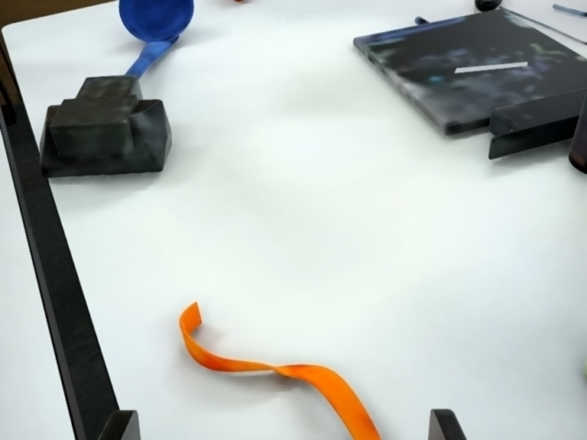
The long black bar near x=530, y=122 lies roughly 34.8 centimetres from the fingertips.
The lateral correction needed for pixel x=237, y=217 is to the left.
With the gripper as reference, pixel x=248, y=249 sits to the left.
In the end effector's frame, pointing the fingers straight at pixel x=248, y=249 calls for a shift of 2.7 centimetres to the left and 1.6 centimetres down.
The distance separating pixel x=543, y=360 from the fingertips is 18.4 centimetres.
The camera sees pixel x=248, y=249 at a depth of 39.2 centimetres.
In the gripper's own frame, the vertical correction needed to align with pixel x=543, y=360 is 4.7 centimetres down.
